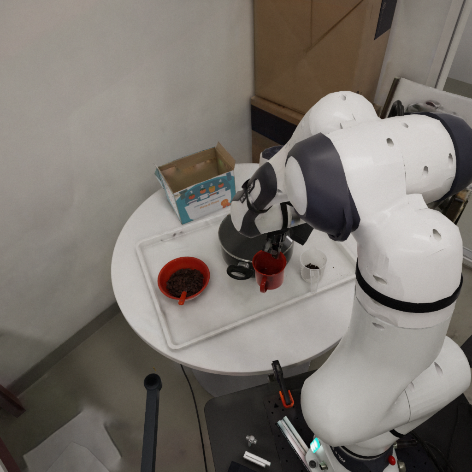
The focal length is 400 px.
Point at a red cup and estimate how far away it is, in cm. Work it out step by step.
Pixel: (274, 279)
Endpoints: (255, 273), (285, 267)
Size in pixels = √((285 − 255)² + (273 − 267)²) = 31 px
True size ≈ 8.4 cm
Depth = focal length × true size / size in pixels = 400 × 8.4 / 31 = 108.4 cm
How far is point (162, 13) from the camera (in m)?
1.45
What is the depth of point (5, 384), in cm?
178.0
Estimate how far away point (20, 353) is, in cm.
175.7
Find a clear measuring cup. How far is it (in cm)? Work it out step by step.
Pixel: (311, 275)
Endpoints: (300, 265), (323, 272)
Size in pixels = √((323 − 300)² + (272 − 265)²) = 24 px
True size ≈ 7.4 cm
Depth = focal length × true size / size in pixels = 400 × 7.4 / 24 = 123.3 cm
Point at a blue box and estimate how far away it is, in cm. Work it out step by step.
Pixel: (209, 179)
Endpoints: (166, 194), (234, 167)
Size in pixels = √((234 − 166)² + (194 − 167)²) = 73 px
True size ≈ 28.1 cm
Depth = focal length × true size / size in pixels = 400 × 28.1 / 73 = 154.0 cm
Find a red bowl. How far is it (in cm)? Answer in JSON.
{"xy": [189, 262], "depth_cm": 131.0}
